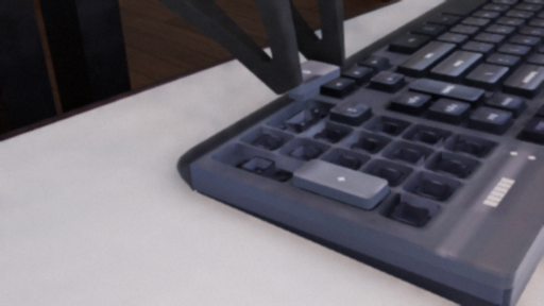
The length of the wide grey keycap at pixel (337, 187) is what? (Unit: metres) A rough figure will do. 0.04 meters.
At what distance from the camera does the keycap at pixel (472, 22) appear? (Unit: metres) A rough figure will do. 0.39 meters.
